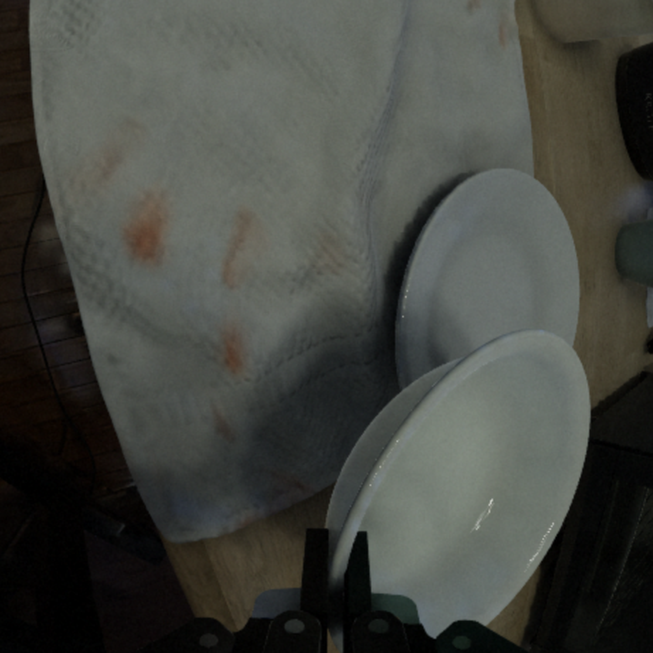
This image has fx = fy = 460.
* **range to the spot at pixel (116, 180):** 15 cm
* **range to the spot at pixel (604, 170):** 34 cm
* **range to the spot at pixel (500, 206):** 24 cm
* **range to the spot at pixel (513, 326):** 28 cm
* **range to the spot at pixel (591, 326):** 35 cm
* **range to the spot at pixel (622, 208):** 36 cm
